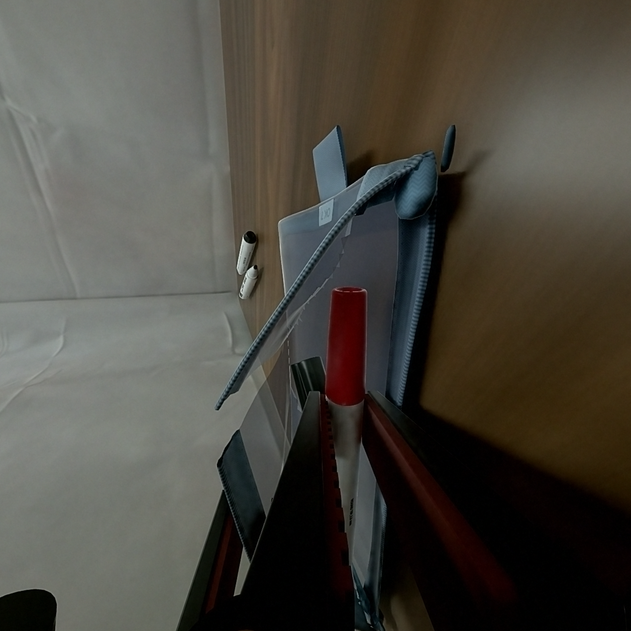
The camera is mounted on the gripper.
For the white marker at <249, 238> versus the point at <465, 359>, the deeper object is the white marker at <249, 238>.
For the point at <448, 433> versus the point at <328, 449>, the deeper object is the point at <448, 433>.
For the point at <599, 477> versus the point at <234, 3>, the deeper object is the point at <234, 3>.
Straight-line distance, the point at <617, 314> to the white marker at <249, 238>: 0.276 m.
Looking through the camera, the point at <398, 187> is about 0.056 m away.
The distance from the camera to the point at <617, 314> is 0.037 m.
